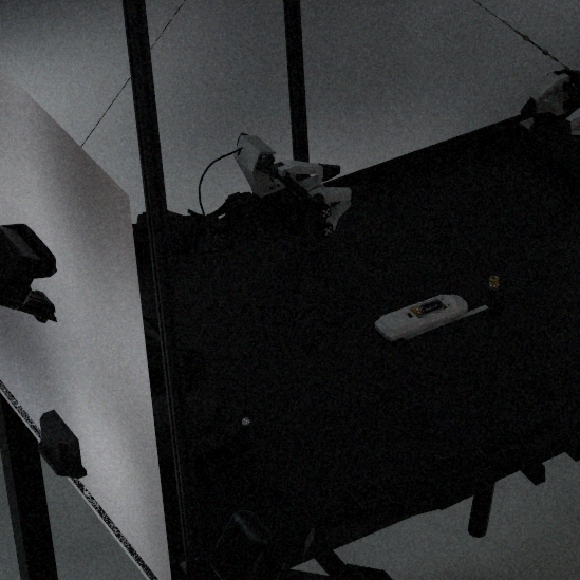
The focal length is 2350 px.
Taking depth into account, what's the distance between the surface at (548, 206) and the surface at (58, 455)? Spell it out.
One hundred centimetres
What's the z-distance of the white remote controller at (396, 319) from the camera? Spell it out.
Three hundred fifty-five centimetres
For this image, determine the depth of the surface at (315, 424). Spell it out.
Three hundred thirty-nine centimetres
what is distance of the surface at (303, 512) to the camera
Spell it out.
Two hundred seventy-six centimetres
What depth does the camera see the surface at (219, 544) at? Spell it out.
Two hundred seventy-five centimetres
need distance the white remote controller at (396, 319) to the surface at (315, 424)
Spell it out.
Twenty-six centimetres
